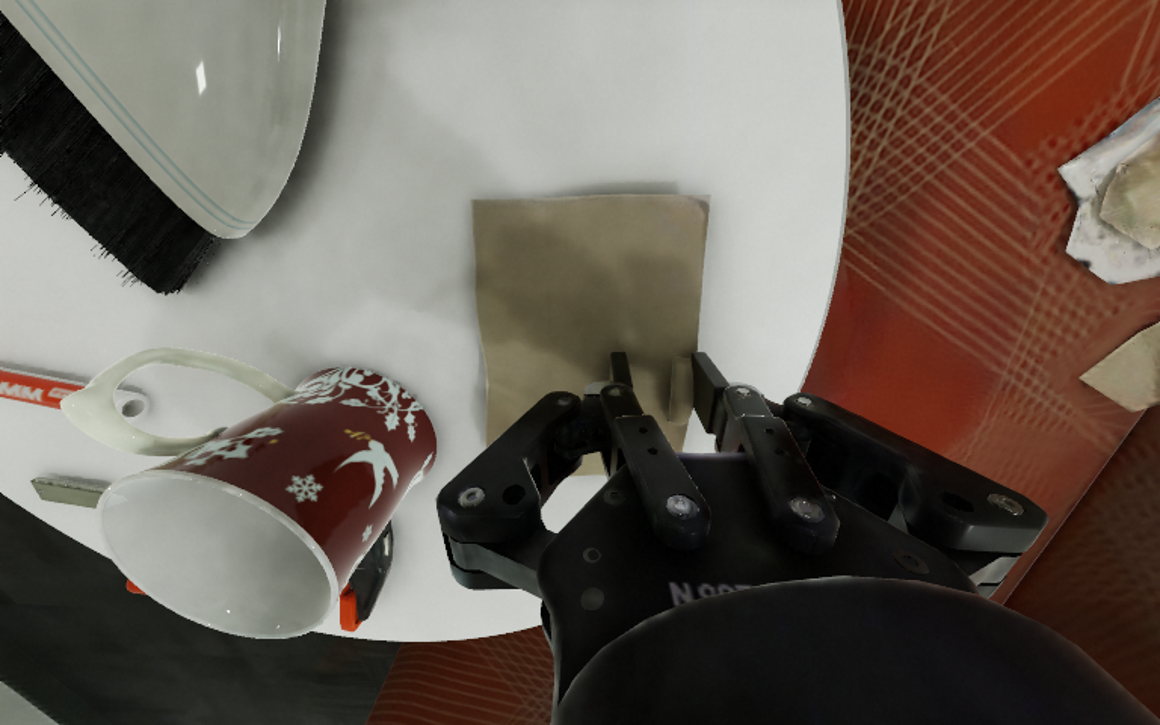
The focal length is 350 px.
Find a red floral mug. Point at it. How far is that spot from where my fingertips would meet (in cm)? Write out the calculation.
Where the fingertips would meet: at (656, 370), depth ≈ 17.1 cm
Red floral mug: at (254, 561), depth ≈ 17.5 cm
Ahead = object depth - fingertip depth = 17.5 - 17.1 = 0.4 cm
Right of the fingertips ≈ -19.9 cm
Down from the fingertips ≈ 9.5 cm
Total distance = sqrt(ahead^2 + right^2 + down^2) = sqrt(0.4^2 + (-19.9)^2 + 9.5^2) = 22.1 cm
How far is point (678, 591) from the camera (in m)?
0.06
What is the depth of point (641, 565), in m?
0.07
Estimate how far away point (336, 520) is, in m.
0.14
